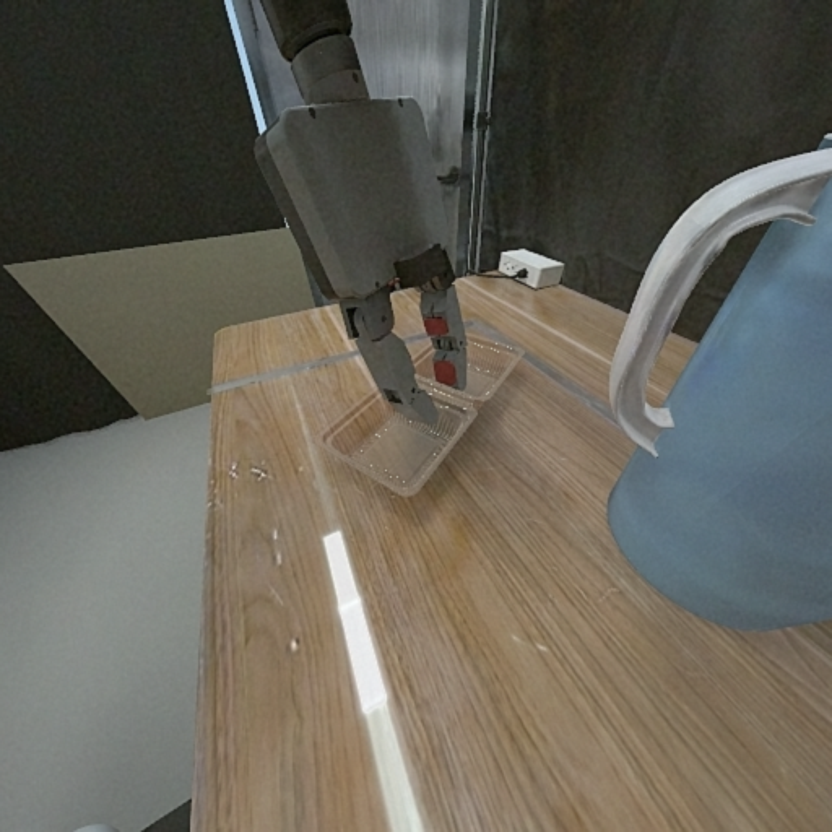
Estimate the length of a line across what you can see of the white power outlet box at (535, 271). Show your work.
Actual size ≈ 15.1 cm
Endpoints: (500, 259), (560, 280)
Apparent size = √((560 - 500)² + (280 - 259)²) = 64 px
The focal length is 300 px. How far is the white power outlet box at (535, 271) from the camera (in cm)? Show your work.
Depth = focal length × actual size / apparent size = 300 × 15.1 / 64 = 70.8 cm
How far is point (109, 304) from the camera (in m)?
1.332
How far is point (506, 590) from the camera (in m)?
0.239
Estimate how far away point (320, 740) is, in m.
0.183
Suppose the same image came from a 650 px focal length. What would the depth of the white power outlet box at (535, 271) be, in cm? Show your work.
Depth = focal length × actual size / apparent size = 650 × 15.1 / 64 = 153.4 cm
